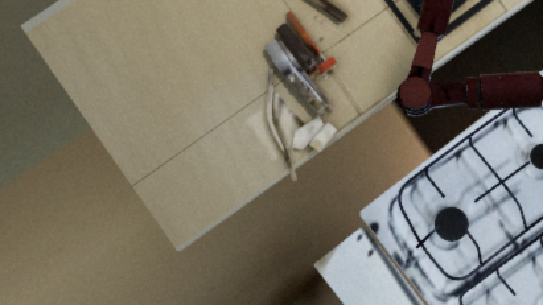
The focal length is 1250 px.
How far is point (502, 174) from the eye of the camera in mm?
2785

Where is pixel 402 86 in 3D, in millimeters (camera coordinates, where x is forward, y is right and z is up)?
(2431, 255, 129)

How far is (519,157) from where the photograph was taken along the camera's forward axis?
9.125 ft

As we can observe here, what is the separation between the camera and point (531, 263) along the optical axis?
2772mm

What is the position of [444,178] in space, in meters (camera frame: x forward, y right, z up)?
(2.799, 0.390, -0.061)

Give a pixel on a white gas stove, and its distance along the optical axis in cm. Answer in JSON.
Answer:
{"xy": [395, 227], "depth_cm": 280.9}

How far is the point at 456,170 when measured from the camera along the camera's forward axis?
279.7 cm

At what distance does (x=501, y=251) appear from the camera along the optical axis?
2.771m

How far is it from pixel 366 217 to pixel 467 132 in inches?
11.70

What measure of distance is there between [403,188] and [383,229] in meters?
0.103

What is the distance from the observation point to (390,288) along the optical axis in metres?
2.811

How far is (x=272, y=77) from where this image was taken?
2.756 meters

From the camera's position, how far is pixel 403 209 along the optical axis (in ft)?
9.185
